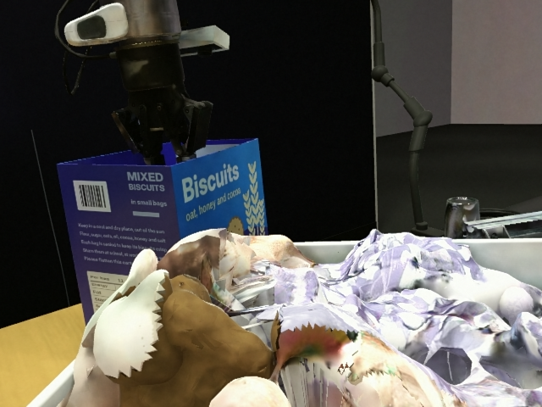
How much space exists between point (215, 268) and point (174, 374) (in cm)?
6.4

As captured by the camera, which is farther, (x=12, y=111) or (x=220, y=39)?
(x=12, y=111)

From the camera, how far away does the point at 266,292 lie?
284 mm

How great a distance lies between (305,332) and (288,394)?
1.41 inches

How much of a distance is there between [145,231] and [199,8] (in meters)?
1.99

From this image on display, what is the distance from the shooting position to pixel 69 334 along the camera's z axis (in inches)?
24.28

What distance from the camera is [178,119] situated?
22.28 inches

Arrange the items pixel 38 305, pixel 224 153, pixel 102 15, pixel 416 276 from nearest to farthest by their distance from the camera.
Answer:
1. pixel 416 276
2. pixel 102 15
3. pixel 224 153
4. pixel 38 305

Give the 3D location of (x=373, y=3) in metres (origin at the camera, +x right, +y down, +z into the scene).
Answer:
(0.230, -0.447, 1.020)

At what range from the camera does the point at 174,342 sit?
215 millimetres

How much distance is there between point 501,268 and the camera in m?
0.38

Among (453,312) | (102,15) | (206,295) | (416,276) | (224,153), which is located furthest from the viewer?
(224,153)

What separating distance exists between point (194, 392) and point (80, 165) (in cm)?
36.4

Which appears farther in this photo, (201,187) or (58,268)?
(58,268)

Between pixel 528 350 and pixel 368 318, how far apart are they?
9.2 cm

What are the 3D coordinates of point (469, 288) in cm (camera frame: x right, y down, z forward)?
(15.2, 6.5, 34.8)

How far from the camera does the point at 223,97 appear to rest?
2.37m

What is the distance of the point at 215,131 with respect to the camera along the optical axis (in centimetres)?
236.9

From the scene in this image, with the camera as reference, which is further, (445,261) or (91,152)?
(91,152)

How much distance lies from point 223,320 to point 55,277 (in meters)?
2.03

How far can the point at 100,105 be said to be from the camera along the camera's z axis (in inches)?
79.10

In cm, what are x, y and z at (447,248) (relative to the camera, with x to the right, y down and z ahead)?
(14.3, 3.6, 36.9)

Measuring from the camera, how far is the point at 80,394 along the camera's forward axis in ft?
0.76
